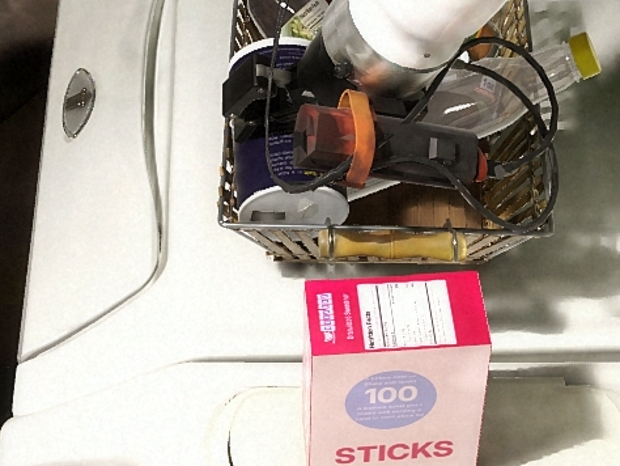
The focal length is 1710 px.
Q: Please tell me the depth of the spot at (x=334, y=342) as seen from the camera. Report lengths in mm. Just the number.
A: 1132
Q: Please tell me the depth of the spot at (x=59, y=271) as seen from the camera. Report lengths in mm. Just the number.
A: 1468
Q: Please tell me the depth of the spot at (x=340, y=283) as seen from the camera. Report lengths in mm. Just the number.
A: 1167
